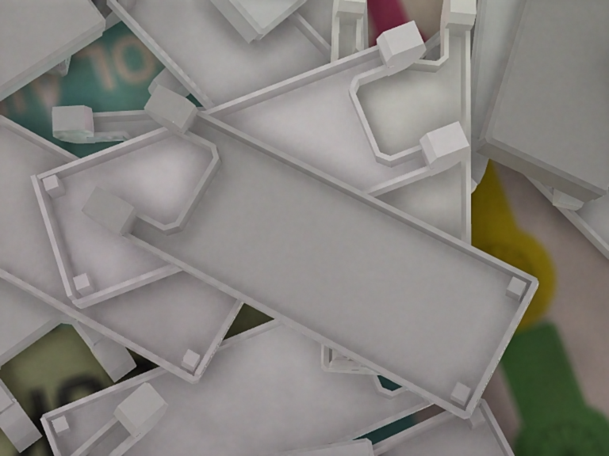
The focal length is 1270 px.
Please report the distance between the lens and the rectangular plastic bracket @ <417, 326>.
A) 307 mm B) 655 mm C) 1398 mm
=> A
What distance is the spot at <80, 399> from the camera at?
A) 501 mm B) 1142 mm C) 756 mm D) 332 mm
=> D
Along the viewing direction, how far away is the spot at <178, 172>?
A) 177 mm B) 332 mm
=> B
Say the depth of the spot at <9, 394>.
A) 220 mm B) 715 mm C) 483 mm D) 326 mm
=> D
Can you estimate how far the rectangular plastic bracket @ <417, 326> is from the spot at <196, 176>?
A) 38 mm B) 71 mm
=> B
Tell me how far into the scene the spot at <374, 136> sits, measured from the camera.
A) 205 mm B) 337 mm
=> B
